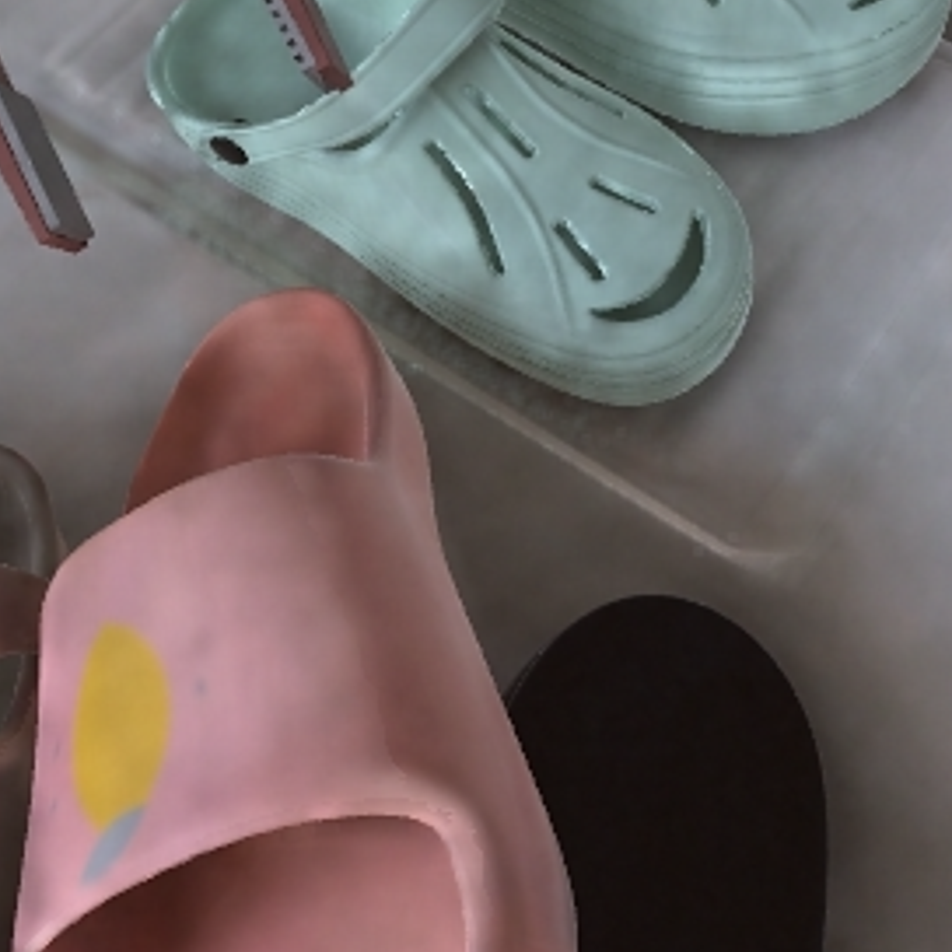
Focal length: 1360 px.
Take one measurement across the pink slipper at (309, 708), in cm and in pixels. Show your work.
Actual size ~ 9.2 cm
Opposite edges: (38, 708), (504, 708)
Size in pixels = 504 - 38 = 466 px
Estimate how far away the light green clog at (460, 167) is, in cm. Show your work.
Actual size ~ 9.0 cm
Opposite edges: (385, 279), (538, 52)
Size in pixels = sqrt((538 - 385)**2 + (279 - 52)**2) = 274 px
Distance = focal length * actual size / size in pixels = 1360 * 9.0 / 274 = 44.7 cm
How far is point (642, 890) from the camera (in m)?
0.308
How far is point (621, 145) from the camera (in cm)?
44.0
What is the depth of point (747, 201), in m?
0.487
